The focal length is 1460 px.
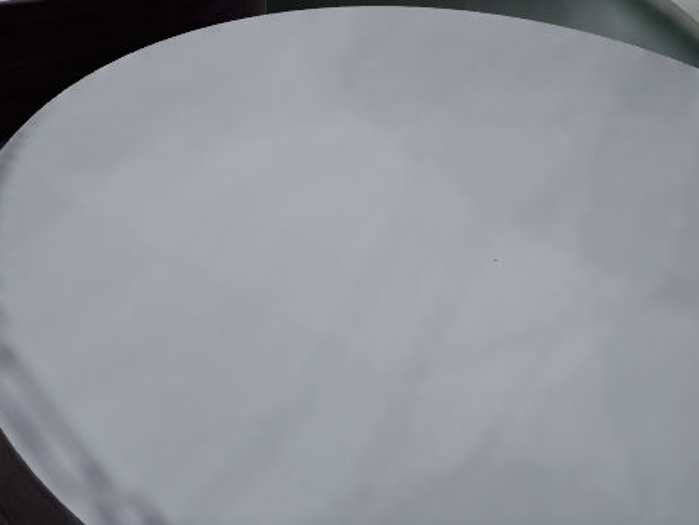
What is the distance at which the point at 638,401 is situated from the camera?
0.225 metres

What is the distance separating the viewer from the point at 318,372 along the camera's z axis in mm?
222

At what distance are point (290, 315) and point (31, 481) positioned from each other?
51 mm

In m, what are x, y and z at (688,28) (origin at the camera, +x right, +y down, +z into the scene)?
(0.082, -0.056, 0.352)

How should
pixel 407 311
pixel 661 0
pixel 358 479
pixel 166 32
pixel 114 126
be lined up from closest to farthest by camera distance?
pixel 358 479, pixel 407 311, pixel 114 126, pixel 166 32, pixel 661 0

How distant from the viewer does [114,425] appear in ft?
0.683

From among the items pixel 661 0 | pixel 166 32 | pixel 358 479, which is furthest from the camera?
pixel 661 0

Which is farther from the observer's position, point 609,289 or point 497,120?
point 497,120

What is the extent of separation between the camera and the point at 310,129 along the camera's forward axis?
10.82 inches

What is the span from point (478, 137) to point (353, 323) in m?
0.063

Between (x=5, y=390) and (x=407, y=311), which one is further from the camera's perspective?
(x=407, y=311)

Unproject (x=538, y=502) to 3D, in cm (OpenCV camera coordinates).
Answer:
(2.7, 3.4, 20.6)

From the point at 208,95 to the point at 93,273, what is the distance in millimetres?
59

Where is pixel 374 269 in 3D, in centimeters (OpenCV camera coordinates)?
(0.4, 0.1, 24.3)

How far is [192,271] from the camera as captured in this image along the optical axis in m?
0.237

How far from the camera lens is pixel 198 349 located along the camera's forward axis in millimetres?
223

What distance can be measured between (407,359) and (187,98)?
0.263ft

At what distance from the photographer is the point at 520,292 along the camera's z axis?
0.243 meters

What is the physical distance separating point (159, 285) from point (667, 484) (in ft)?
0.278

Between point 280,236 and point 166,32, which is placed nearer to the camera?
point 280,236

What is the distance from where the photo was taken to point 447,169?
26.9 centimetres

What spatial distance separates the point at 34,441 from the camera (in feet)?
0.670

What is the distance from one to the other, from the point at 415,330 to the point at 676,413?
4.2 cm
